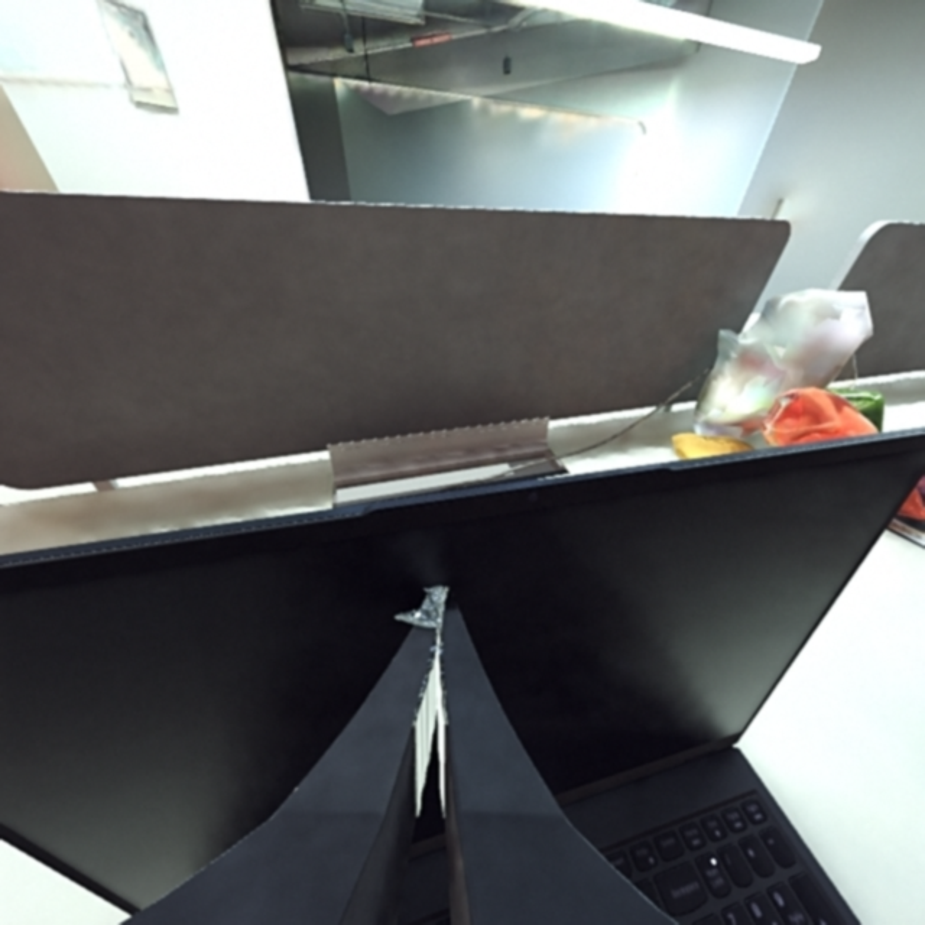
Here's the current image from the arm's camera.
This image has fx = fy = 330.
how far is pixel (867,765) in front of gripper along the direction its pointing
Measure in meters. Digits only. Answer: 0.059
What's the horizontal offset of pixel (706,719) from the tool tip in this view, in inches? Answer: 6.1 right
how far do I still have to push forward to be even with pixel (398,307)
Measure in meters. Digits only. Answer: 0.410
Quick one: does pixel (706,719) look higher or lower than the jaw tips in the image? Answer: Lower.
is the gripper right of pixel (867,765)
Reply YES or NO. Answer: NO.
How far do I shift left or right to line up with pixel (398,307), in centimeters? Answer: 8.3 left
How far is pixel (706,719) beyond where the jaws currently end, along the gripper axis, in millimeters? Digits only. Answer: 44
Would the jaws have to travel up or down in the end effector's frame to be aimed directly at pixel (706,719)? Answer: down
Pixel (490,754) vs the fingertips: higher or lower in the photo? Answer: Lower.
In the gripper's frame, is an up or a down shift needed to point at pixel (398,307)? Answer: up
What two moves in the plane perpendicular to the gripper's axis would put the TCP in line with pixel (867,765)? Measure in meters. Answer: 0.311 right, then 0.224 down
